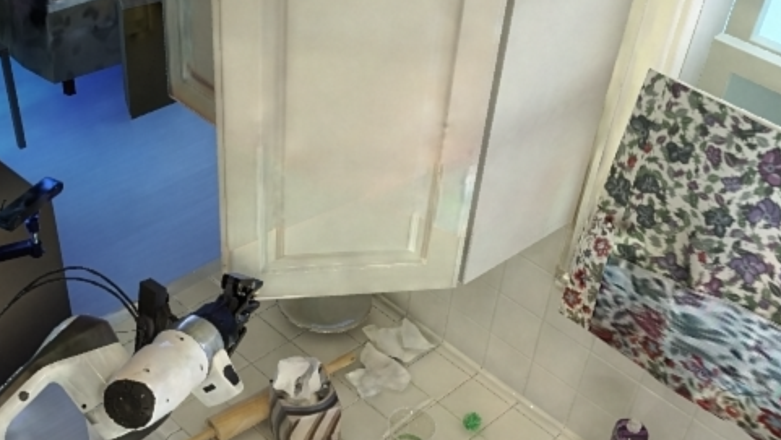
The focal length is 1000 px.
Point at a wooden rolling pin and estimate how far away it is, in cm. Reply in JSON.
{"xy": [223, 427], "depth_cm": 193.9}
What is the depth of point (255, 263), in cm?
151.0
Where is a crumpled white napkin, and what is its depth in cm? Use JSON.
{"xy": [379, 364], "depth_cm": 213.3}
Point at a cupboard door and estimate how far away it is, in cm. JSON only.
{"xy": [349, 185], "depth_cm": 143.4}
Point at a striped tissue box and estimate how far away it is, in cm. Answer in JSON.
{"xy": [315, 431], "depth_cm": 189.6}
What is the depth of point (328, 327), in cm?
221.6
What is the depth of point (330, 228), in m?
1.482
